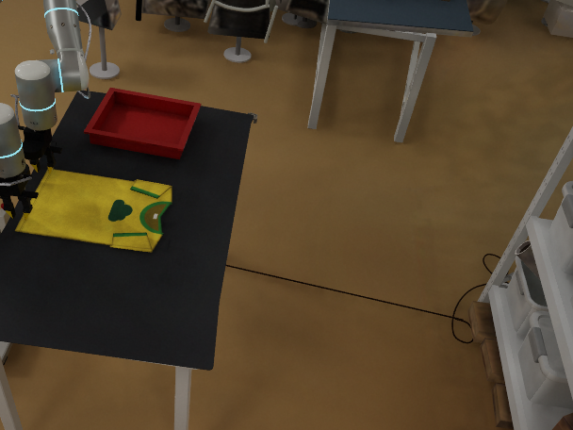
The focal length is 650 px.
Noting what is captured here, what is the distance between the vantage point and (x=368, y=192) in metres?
3.445

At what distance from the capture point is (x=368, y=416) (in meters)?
2.467

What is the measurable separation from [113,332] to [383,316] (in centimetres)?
144.9

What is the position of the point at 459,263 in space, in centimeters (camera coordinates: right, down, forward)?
(83.0, 23.4, 314.7)

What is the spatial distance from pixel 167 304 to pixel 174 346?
5.71 inches

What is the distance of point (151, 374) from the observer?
246.6 cm

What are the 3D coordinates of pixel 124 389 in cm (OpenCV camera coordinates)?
(-61.0, 66.0, 240.3)

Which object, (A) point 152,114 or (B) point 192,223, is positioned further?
(A) point 152,114

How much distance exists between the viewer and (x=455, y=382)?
2639mm

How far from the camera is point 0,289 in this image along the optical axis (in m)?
1.748

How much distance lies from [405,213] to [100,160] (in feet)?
5.628

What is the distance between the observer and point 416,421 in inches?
97.71

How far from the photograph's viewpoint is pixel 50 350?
2.482 meters

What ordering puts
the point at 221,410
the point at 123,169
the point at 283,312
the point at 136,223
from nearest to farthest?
the point at 136,223 → the point at 123,169 → the point at 221,410 → the point at 283,312

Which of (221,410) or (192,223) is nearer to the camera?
(192,223)

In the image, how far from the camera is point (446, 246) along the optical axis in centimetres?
322.2

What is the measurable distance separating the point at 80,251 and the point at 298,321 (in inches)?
44.96
